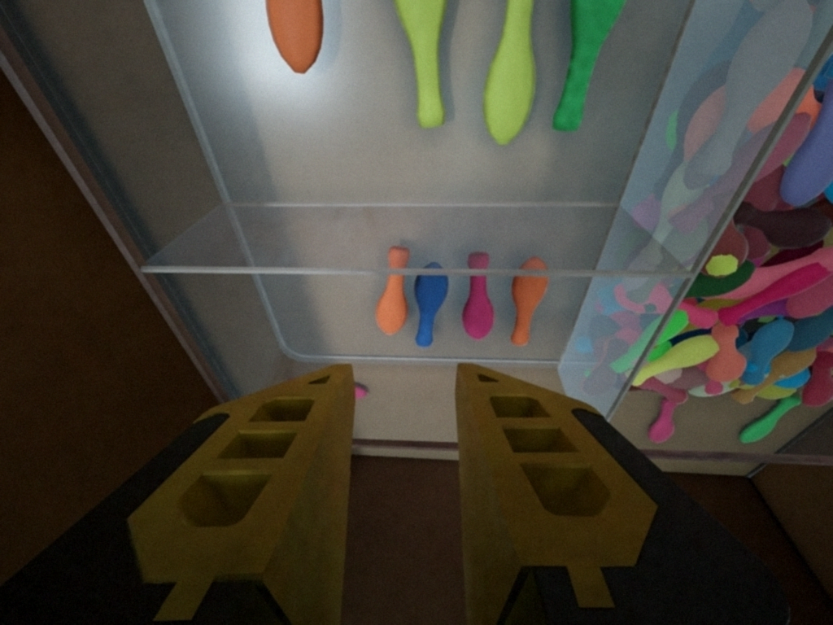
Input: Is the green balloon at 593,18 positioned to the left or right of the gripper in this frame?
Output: Relative to the end effector, the green balloon at 593,18 falls on the right.
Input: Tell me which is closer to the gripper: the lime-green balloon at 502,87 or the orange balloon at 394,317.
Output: Of the lime-green balloon at 502,87 and the orange balloon at 394,317, the one the claw is nearest to is the orange balloon.
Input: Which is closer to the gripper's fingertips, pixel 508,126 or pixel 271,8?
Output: Relative to the fingertips, the closer of pixel 508,126 and pixel 271,8 is pixel 508,126.
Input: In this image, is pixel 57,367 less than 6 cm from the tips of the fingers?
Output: no
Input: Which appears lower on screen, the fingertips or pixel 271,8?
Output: In the 2D image, the fingertips appear lower than pixel 271,8.
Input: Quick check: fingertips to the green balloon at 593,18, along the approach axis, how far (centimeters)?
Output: Along where the gripper points, the separation between its tips and the green balloon at 593,18 is 4.7 cm.
